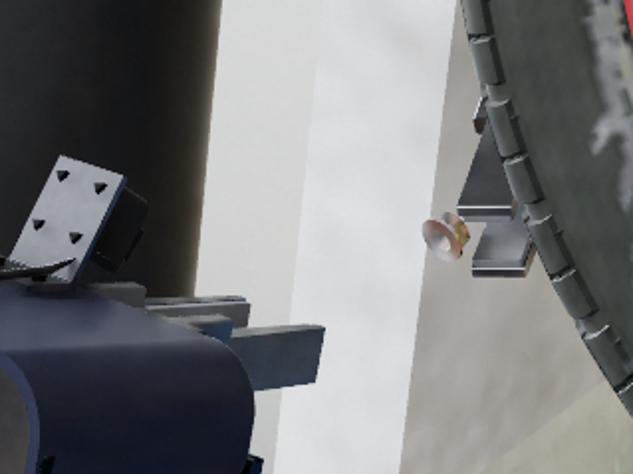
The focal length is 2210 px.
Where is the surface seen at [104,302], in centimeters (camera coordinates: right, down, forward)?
(-6.0, 1.9, 62.6)

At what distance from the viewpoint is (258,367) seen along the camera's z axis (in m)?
0.686

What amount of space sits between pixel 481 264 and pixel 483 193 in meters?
0.027

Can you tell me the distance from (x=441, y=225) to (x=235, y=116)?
6.146 feet

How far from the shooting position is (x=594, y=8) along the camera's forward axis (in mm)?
548

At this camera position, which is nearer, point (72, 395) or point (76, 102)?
point (72, 395)

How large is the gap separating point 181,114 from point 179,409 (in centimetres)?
36.8

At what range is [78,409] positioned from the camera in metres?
0.546

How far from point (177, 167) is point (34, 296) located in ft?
1.063

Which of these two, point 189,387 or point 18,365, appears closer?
point 18,365

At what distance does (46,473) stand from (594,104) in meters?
0.162

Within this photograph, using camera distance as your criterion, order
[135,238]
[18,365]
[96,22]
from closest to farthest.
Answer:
[18,365] → [135,238] → [96,22]

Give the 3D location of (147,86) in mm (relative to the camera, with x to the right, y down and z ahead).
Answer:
(-70, -62, 908)

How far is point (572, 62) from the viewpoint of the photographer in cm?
54.8

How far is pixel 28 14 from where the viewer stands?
0.880 metres

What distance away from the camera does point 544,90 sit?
55.2 centimetres

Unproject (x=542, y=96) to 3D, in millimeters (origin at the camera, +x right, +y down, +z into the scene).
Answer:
(56, -35, 552)

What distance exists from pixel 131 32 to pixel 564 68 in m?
0.375

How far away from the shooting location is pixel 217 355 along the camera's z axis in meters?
0.596

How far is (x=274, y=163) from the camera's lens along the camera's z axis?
257.9 cm

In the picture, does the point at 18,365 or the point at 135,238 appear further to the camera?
the point at 135,238

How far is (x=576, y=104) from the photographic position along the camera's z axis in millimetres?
548

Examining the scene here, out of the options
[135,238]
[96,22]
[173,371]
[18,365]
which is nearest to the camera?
[18,365]
